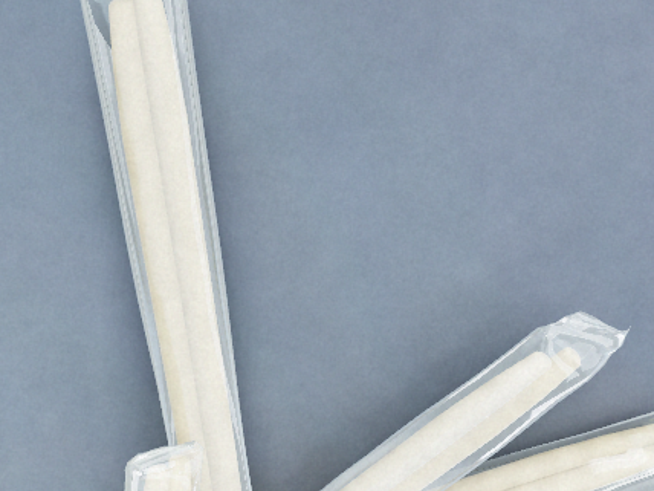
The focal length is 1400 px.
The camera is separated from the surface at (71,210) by 22.8cm.
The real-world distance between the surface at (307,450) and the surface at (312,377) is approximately 2.0cm.
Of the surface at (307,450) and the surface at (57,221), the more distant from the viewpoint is the surface at (307,450).
